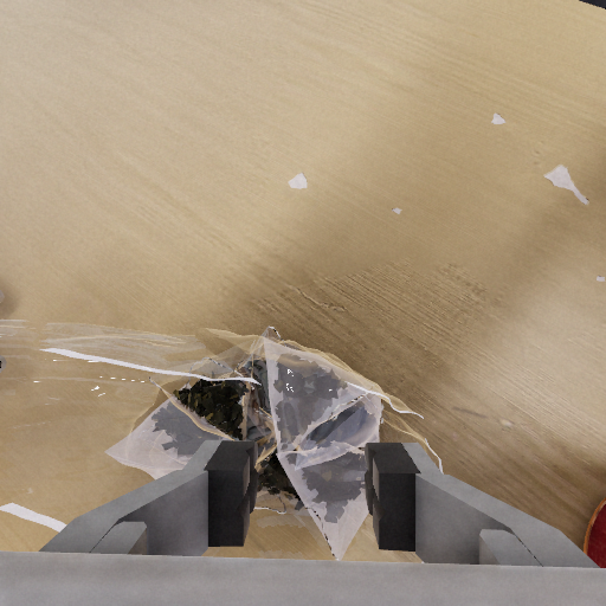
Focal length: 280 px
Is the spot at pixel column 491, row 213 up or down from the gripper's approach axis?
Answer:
up
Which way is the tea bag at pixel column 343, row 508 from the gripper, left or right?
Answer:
right
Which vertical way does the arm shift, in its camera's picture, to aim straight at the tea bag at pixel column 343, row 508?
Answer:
down
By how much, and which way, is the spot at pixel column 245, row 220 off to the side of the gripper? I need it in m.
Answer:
0.051 to the left
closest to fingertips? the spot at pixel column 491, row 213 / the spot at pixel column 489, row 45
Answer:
spot at pixel column 491, row 213
